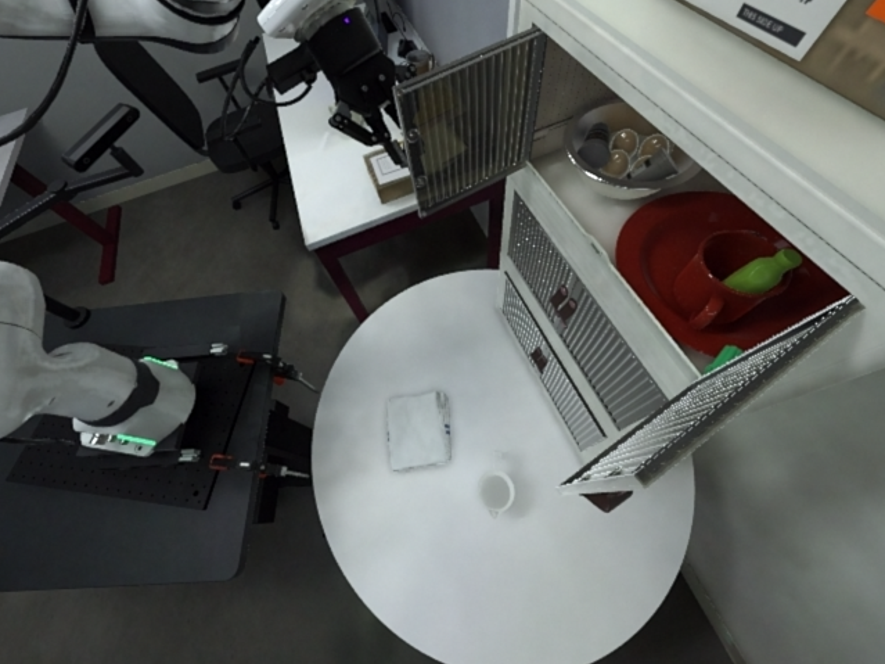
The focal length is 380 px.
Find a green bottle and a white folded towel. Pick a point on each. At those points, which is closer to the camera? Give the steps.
Green bottle: pixel (784, 259), depth ~ 37.4 cm
White folded towel: pixel (430, 445), depth ~ 93.0 cm
Compare the depths: 37.4 < 93.0
Answer: green bottle
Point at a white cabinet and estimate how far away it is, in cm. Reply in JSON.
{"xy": [734, 93], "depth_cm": 28.3}
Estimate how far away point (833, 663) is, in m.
0.808
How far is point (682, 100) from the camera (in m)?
0.290
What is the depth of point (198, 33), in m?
0.417
